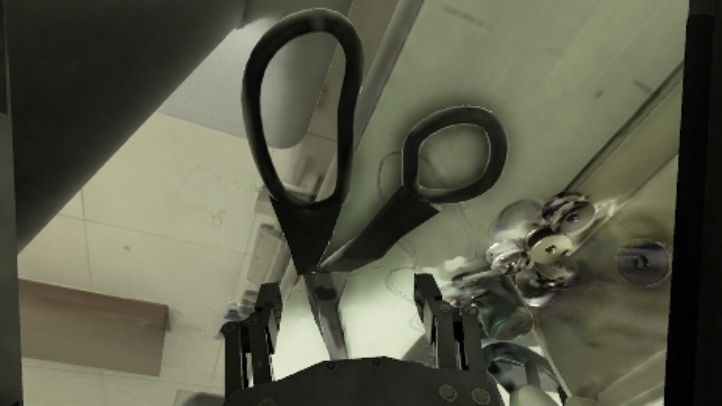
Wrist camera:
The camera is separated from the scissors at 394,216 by 165 mm.
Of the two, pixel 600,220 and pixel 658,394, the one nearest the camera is pixel 658,394.
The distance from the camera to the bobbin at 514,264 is 193 mm.
